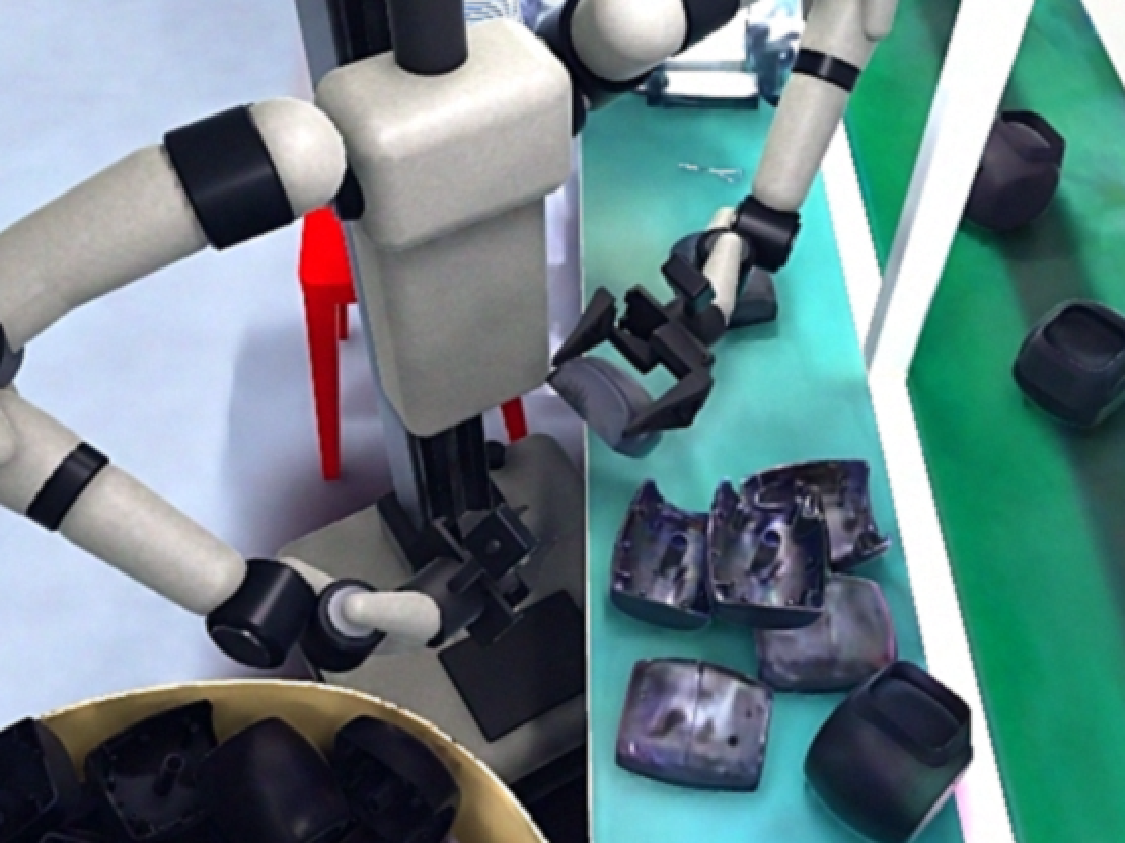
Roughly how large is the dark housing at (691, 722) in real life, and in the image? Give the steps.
Physical size ~ 12.0 cm
Opposite edges: (622, 709), (768, 738)
Size in pixels = sqrt((768 - 622)**2 + (738 - 709)**2) = 149 px
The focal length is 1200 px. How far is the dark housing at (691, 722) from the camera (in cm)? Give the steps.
Depth = focal length * physical size / size in pixels = 1200 * 12.0 / 149 = 96.6 cm
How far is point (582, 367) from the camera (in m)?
1.067
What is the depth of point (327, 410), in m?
1.933
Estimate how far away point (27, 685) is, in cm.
180.7
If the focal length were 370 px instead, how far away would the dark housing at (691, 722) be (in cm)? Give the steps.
Depth = focal length * physical size / size in pixels = 370 * 12.0 / 149 = 29.8 cm
